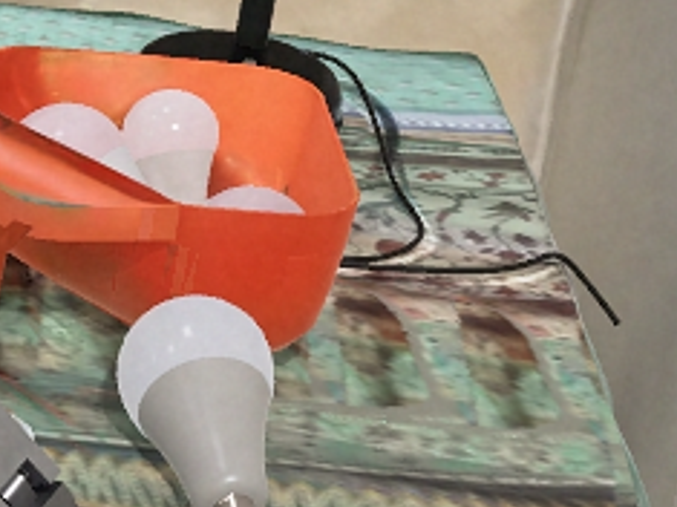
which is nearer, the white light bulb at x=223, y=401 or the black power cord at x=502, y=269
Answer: The white light bulb
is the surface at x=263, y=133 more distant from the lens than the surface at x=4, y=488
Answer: Yes
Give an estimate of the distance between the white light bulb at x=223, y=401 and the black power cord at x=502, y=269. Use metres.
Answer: ~0.38 m
